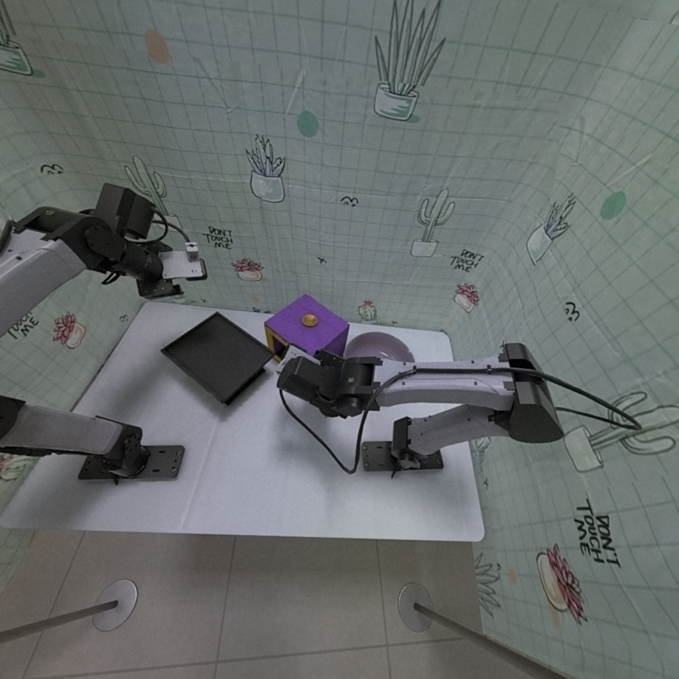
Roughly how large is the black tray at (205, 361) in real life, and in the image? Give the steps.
True size ≈ 21.8 cm
Edge pixels: (190, 329), (253, 382)
Size in pixels = √((253 - 190)² + (382 - 329)²) = 82 px
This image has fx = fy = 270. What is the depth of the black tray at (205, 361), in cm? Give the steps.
Depth = focal length × true size / size in pixels = 270 × 21.8 / 82 = 71.8 cm
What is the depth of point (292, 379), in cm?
44.0
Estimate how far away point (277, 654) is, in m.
0.96
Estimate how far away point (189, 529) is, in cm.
56.4
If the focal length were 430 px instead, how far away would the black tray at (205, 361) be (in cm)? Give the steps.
Depth = focal length × true size / size in pixels = 430 × 21.8 / 82 = 114.3 cm
